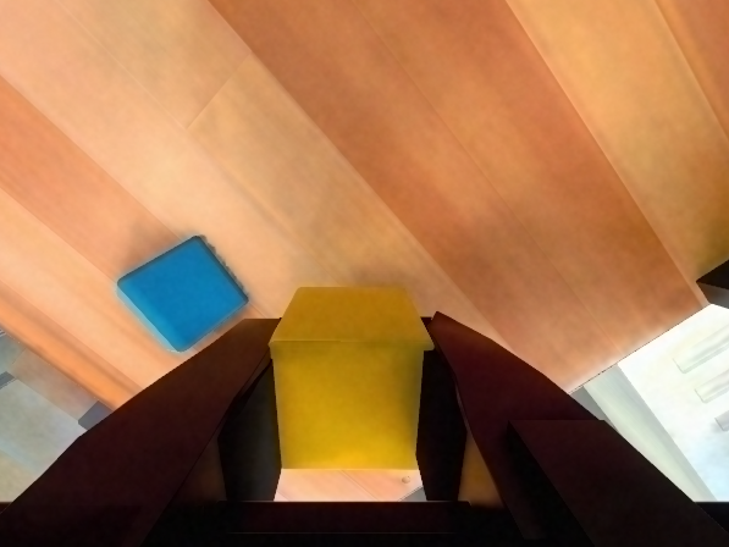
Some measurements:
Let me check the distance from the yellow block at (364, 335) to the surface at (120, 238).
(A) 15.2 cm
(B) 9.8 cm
(B) 9.8 cm
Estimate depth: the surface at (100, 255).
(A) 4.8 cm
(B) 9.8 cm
(B) 9.8 cm
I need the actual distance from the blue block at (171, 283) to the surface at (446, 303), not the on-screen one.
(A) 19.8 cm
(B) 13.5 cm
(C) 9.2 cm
(C) 9.2 cm
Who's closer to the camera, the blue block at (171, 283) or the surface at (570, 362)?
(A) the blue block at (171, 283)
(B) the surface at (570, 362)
(A) the blue block at (171, 283)
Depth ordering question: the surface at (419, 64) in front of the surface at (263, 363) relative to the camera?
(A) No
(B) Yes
(A) No
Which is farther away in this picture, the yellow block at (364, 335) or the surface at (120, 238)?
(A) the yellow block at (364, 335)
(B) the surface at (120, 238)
(B) the surface at (120, 238)
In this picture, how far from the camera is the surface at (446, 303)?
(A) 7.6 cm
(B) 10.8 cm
(B) 10.8 cm
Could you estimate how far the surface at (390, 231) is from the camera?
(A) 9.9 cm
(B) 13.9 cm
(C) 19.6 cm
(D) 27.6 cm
(A) 9.9 cm
